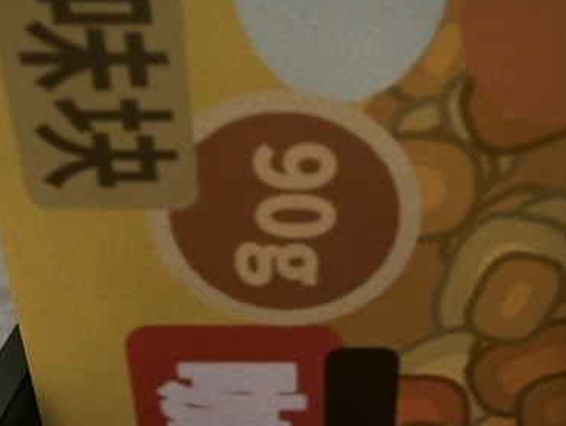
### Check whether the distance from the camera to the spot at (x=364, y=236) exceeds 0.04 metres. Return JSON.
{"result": true}

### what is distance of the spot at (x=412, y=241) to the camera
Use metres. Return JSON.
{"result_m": 0.076}

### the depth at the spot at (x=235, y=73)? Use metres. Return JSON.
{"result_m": 0.068}

